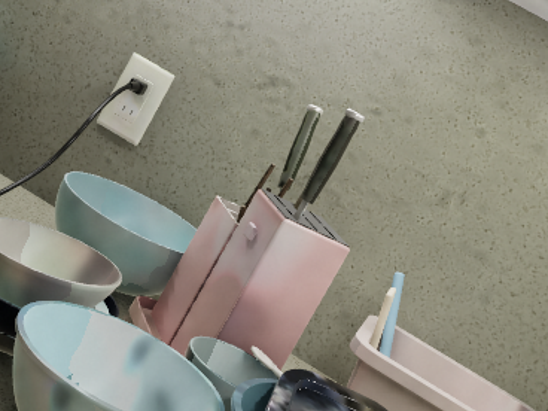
### Which is closer: point (541, 179), the light blue bowl near (85, 396)? Return JSON.
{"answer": "light blue bowl near (85, 396)"}

### From this vantage point, how far off is point (88, 384)? [metres] Return JSON.
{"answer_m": 1.00}

### Is point (163, 116) in excess of 3.6 meters from the lens? Return JSON.
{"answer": false}

### How far does the camera sit from point (146, 218)? [metres] Return JSON.
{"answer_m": 1.48}

### What's the camera's distance to point (110, 222)? [metres] Return JSON.
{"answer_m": 1.27}

